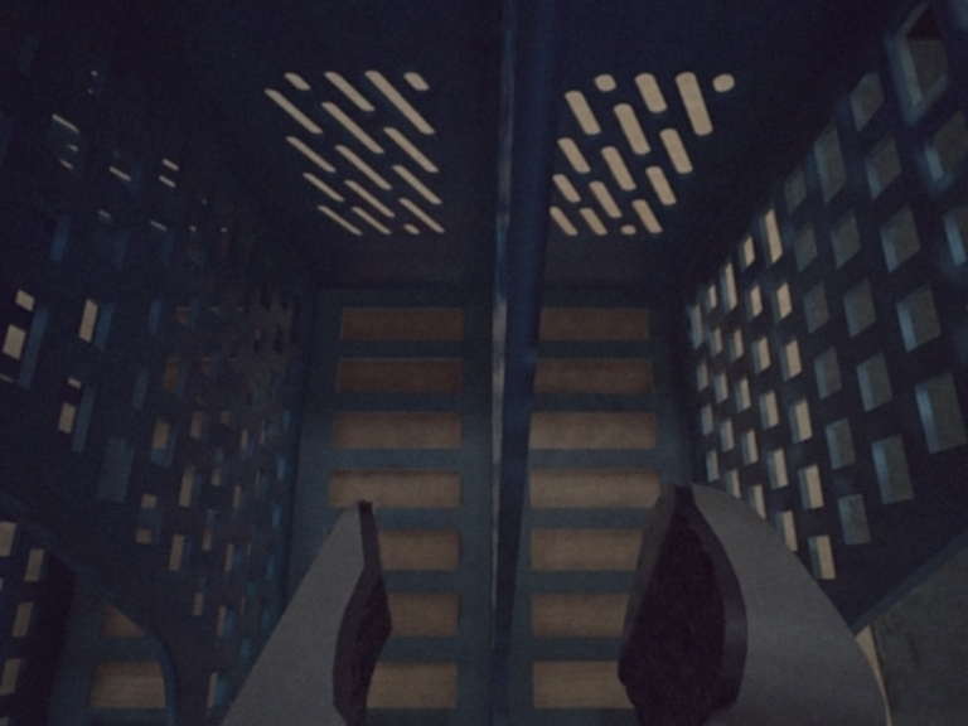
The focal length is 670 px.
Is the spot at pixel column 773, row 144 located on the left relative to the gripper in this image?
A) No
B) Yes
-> A
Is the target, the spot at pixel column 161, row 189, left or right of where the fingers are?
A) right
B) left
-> B
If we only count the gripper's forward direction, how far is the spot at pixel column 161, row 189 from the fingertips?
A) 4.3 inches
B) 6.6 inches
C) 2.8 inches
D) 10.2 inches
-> C
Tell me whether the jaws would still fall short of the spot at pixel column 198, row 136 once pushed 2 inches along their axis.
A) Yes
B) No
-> A
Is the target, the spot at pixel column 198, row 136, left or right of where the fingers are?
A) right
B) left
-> B
